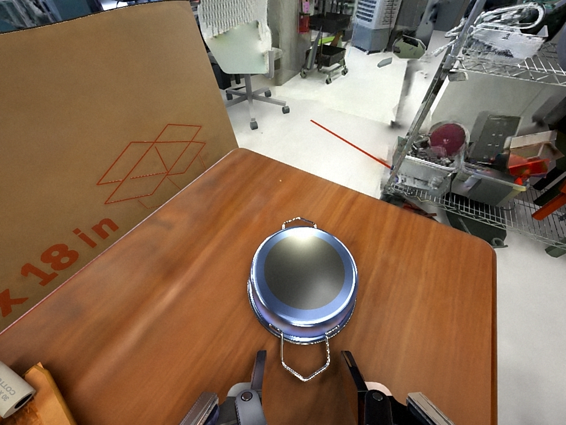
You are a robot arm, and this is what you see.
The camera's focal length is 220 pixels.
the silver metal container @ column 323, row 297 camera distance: 16.6 centimetres
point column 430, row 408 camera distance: 10.3 centimetres
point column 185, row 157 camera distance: 30.8 centimetres
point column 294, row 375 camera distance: 15.7 centimetres
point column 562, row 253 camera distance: 103.3 centimetres
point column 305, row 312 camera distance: 15.9 centimetres
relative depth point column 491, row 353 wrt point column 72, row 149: -3.4 centimetres
